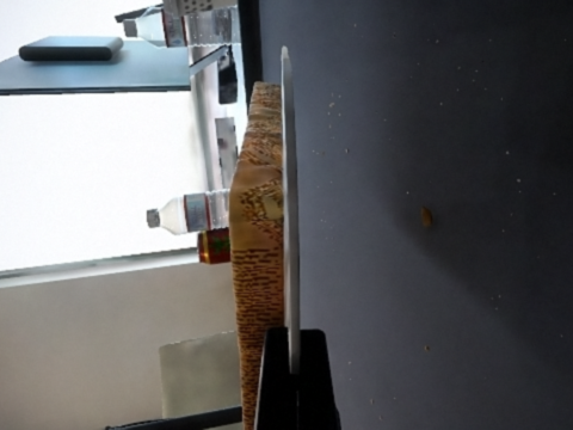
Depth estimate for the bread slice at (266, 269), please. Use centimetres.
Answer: 8.1 centimetres
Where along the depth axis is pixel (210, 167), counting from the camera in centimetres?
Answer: 197.7 centimetres
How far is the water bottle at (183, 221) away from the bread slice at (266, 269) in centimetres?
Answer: 57.8 centimetres
